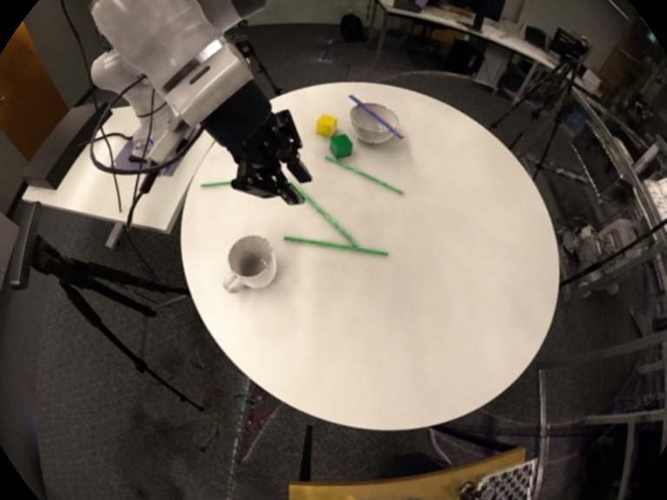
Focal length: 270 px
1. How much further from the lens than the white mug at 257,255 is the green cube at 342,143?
approx. 0.129m
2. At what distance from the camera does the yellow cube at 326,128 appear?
approx. 0.752m
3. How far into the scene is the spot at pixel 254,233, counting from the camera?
approx. 0.626m
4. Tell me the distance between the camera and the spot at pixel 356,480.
approx. 0.927m
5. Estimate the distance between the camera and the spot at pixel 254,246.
approx. 0.552m
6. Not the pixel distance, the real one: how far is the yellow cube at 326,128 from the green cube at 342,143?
approx. 0.094m
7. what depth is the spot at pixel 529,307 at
approx. 0.585m
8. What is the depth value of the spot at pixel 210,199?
approx. 0.662m
